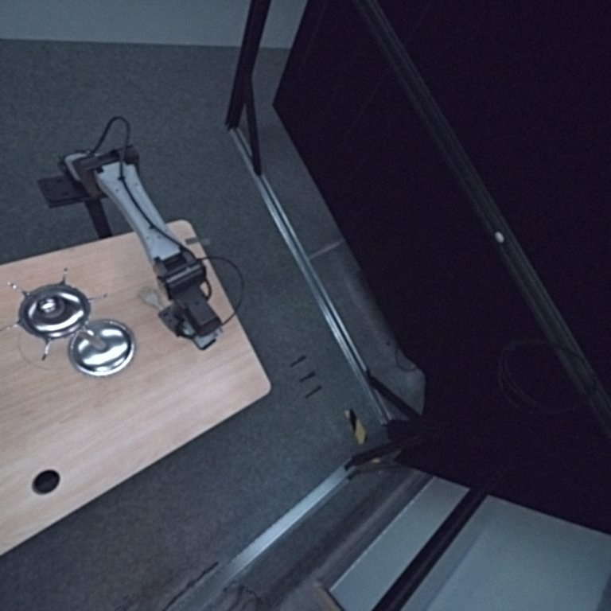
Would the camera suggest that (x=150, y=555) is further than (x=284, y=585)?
No

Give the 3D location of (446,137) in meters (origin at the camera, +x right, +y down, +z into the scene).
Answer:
(0.407, -0.485, 0.876)

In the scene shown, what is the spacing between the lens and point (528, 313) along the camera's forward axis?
1.18m

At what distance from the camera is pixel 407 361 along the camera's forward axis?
1915mm

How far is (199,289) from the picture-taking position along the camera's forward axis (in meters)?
0.61

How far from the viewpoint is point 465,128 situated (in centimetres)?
113.5

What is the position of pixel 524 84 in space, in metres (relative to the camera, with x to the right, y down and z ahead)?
(0.673, -0.678, 0.933)

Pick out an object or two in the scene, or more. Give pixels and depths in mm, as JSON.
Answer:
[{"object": "silver metal kitchenware", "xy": [107, 351], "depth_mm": 763}]

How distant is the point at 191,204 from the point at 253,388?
3.814 ft

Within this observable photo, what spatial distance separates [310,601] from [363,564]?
280mm

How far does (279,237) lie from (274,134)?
751mm

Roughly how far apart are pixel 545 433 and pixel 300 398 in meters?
1.00

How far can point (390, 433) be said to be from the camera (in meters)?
1.68

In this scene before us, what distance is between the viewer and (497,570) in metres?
1.07

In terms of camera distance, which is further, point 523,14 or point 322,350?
point 322,350

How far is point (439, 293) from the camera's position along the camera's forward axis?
148.1cm

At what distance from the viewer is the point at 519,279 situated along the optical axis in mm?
866

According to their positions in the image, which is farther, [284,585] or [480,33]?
[284,585]
